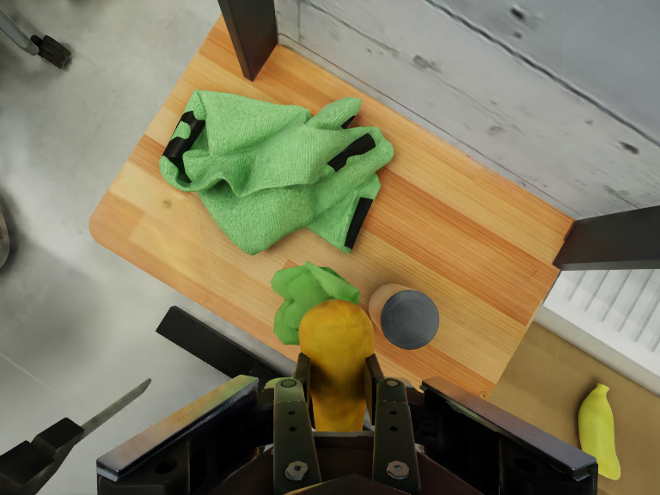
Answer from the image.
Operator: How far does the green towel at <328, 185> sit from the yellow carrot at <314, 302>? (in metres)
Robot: 0.122 meters
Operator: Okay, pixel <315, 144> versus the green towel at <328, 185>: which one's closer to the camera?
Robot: Pixel <315, 144>
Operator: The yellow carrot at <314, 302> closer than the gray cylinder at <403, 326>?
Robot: Yes
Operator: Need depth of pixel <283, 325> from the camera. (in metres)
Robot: 0.204 meters
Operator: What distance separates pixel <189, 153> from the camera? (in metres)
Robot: 0.278 meters
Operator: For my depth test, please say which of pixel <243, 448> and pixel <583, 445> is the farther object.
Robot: Pixel <583, 445>
